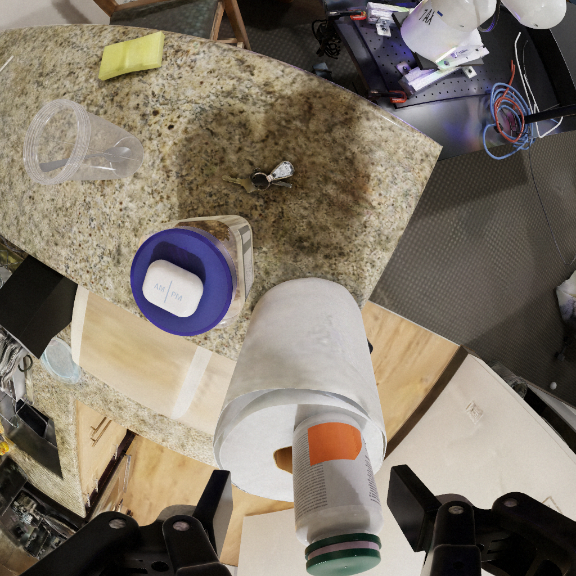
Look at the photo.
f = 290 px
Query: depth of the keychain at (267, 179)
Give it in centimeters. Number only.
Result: 39.2
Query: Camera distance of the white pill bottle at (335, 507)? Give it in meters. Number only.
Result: 0.114
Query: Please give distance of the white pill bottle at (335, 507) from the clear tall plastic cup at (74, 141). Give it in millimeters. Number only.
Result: 491
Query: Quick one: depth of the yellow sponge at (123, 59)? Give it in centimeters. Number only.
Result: 32.0
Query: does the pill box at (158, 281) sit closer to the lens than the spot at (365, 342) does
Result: Yep.
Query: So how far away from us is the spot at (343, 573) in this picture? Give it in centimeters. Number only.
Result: 9.7
